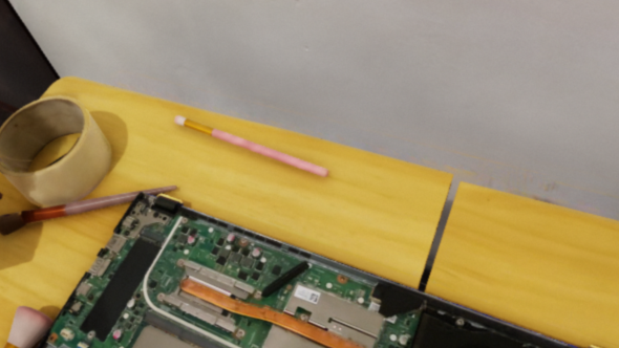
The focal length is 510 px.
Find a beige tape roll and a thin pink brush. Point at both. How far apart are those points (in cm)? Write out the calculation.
Beige tape roll: pixel (95, 152), depth ≈ 43.7 cm
Thin pink brush: pixel (304, 164), depth ≈ 40.6 cm
Gap across the image ≈ 17.6 cm
Depth gap = 43.7 - 40.6 = 3.1 cm
Total distance = √(gap across the image² + depth gap²) = √(17.6² + 3.1²) = 17.9 cm
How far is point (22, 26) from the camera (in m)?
1.023
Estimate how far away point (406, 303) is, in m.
0.315
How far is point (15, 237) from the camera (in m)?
0.436
